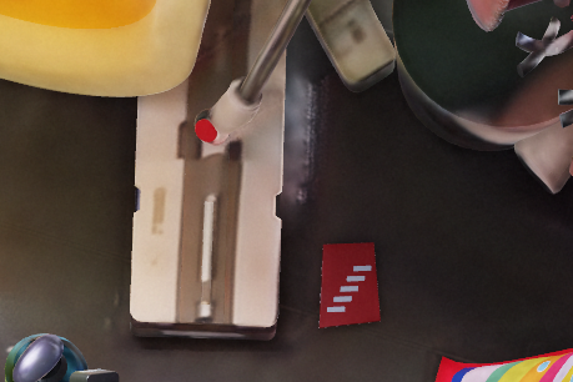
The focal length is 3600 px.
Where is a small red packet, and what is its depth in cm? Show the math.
Location: (345, 296)
Edges: (343, 243), (350, 324)
Span in the image = √((350 - 343)² + (324 - 243)²) = 81 px
True span ≈ 8.3 cm
Depth = focal length · true span / span in the image = 3600 · 8.3 / 81 = 368.9 cm
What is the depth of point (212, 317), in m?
3.571
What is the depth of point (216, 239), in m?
3.587
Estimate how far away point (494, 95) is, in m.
3.469
